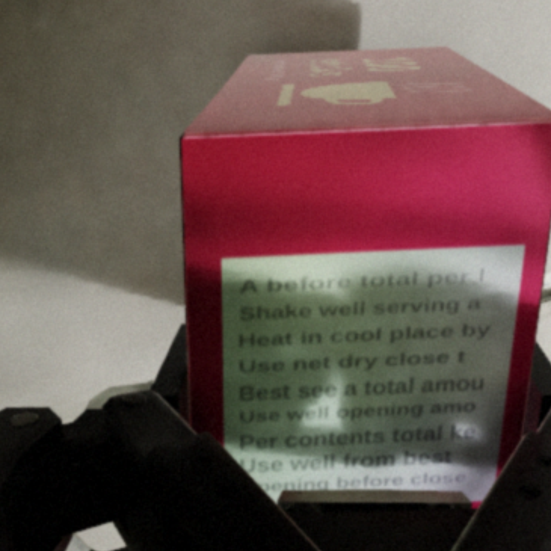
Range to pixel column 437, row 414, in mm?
Roughly 165 mm from the viewpoint.
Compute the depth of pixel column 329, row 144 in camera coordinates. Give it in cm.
Maybe 14.4 cm.
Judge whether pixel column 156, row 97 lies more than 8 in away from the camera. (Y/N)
Y
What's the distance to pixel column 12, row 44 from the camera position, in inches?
12.7 in, roughly.
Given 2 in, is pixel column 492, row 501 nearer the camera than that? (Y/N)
N
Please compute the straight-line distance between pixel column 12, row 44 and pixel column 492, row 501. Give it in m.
That's roughly 0.276 m.
